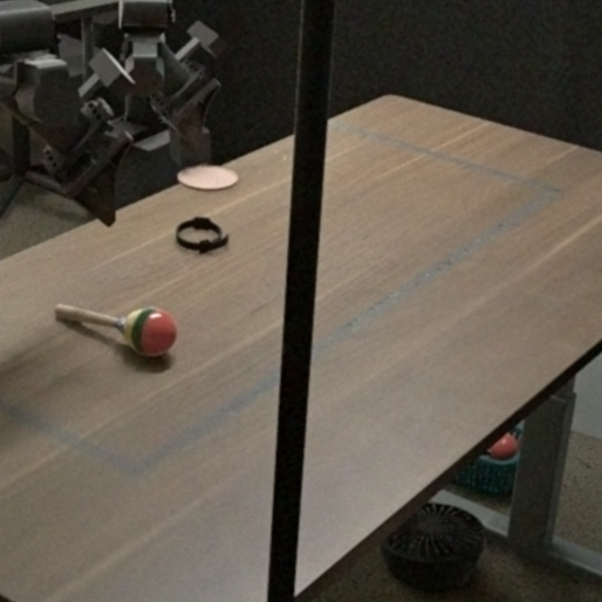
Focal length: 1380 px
The striped maraca at x=158, y=335 lies at roughly 5.4 ft from the camera.
The range from the camera to point x=217, y=183 is 7.1 ft.
The Euclidean distance from the pink round coaster at x=217, y=180 to the striped maraca at x=158, y=335 measures 1.9 ft.
Seen from the camera, point x=40, y=436 lies at a depth of 5.0 ft.
Going straight from point x=445, y=294 to point x=327, y=159 covers 1.6 ft.
